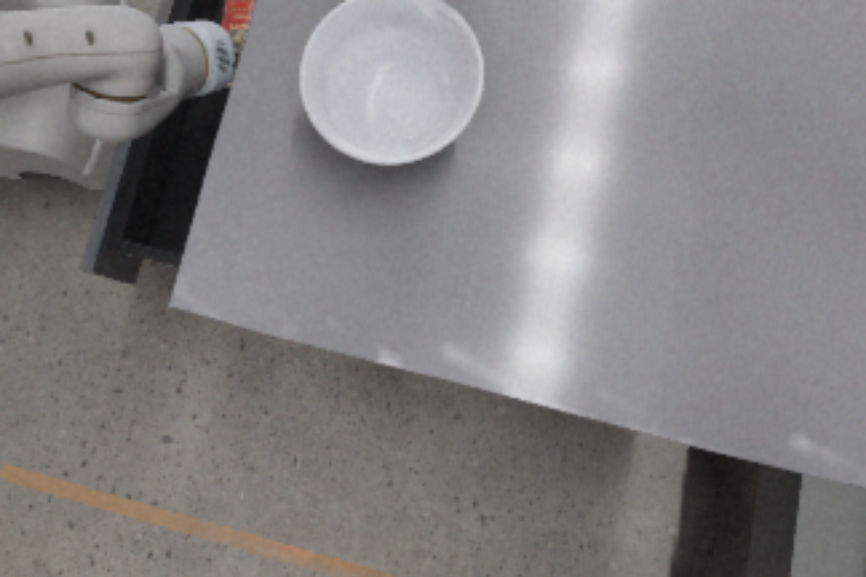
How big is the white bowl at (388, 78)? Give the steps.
Physical span ≈ 12.9 cm
Edges: (327, 141), (456, 12)
Apparent span = sqrt((456 - 327)^2 + (141 - 12)^2) = 182 px
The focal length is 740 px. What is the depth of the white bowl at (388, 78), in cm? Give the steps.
Distance = focal length * physical span / apparent span = 740 * 12.9 / 182 = 52.5 cm
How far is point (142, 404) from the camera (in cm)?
146.7
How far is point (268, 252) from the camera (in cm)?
57.9
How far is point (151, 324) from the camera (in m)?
1.493
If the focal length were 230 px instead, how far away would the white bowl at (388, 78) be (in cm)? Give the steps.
Distance = focal length * physical span / apparent span = 230 * 12.9 / 182 = 16.3 cm
